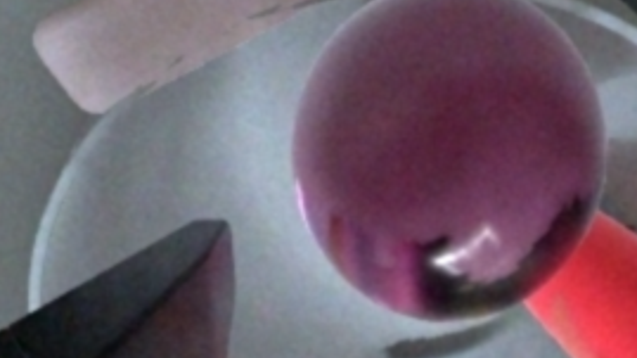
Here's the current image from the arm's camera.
Input: Is pixel <181, 36> or is pixel <567, 29> the farther one from the camera? Use a full sentence.
Output: Measured from the camera, the farther of pixel <181, 36> and pixel <567, 29> is pixel <567, 29>.
Input: In this image, which is closer: pixel <36, 174> or the purple round toy at <391, 124>? Use a full sentence.
Output: From the camera's viewpoint, the closer of pixel <36, 174> and the purple round toy at <391, 124> is the purple round toy at <391, 124>.
Input: Please report the distance between the lens and pixel <484, 62>. Use a full sentence.
Output: The estimated depth of pixel <484, 62> from the camera is 11.8 cm.
Input: From the camera, how far is pixel <278, 176>? Use a full sentence.
Output: Judging by eye, pixel <278, 176> is 18.9 cm from the camera.
Input: Compute the norm of the vector from the purple round toy at <391, 124> to pixel <567, 29>. Use a full sentence.
Output: As the crow flies, the purple round toy at <391, 124> to pixel <567, 29> is 6.5 cm.
Input: What's the as-the-crow-flies distance from pixel <249, 266> to pixel <181, 36>? Use a full sentence.
Output: The actual distance between pixel <249, 266> and pixel <181, 36> is close to 8.6 cm.
Input: Tell me if pixel <399, 202> is beyond 7 cm from the camera.
Output: Yes.
Input: What's the depth to pixel <249, 266>? Tell me briefly.
Output: Measured from the camera, pixel <249, 266> is 19.9 cm away.
